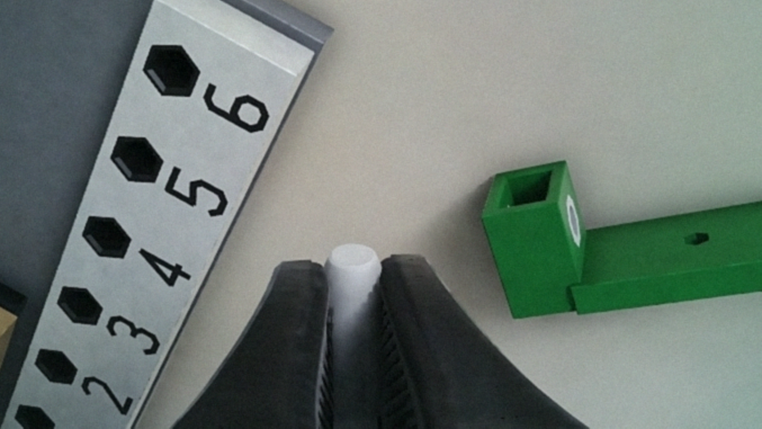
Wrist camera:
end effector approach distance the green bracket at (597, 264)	6 centimetres
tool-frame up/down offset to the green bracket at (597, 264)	Down: 3 centimetres
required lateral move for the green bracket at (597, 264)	Right
